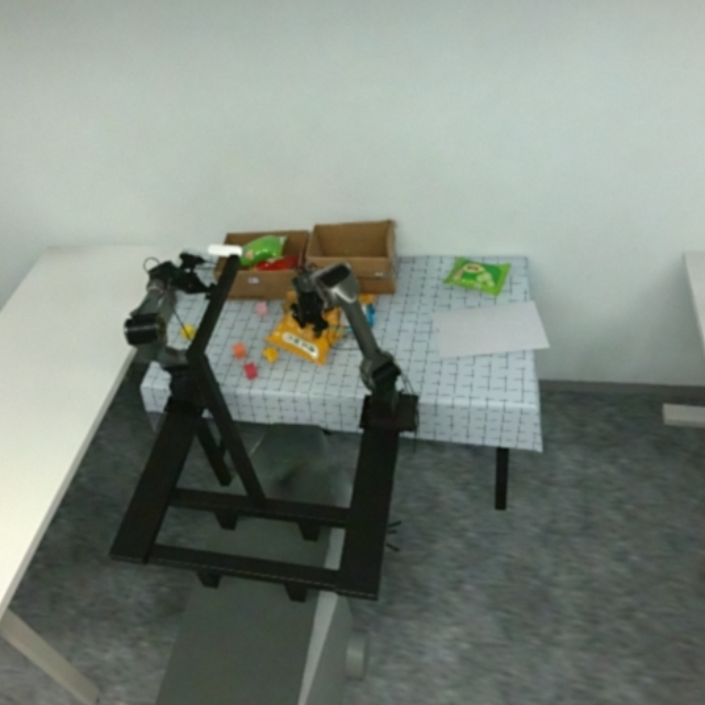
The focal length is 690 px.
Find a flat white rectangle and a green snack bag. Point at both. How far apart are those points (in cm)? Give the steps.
Flat white rectangle: pixel (487, 326), depth ≈ 217.2 cm
Green snack bag: pixel (492, 278), depth ≈ 224.9 cm
Difference in the image plane ≈ 15.6 cm
Depth difference = 224.9 - 217.2 = 7.7 cm
Total distance = √(difference in the image plane² + depth difference²) = √(15.6² + 7.7²) = 17.4 cm
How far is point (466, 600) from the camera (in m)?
2.297
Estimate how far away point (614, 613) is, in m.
2.194
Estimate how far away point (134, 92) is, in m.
2.220
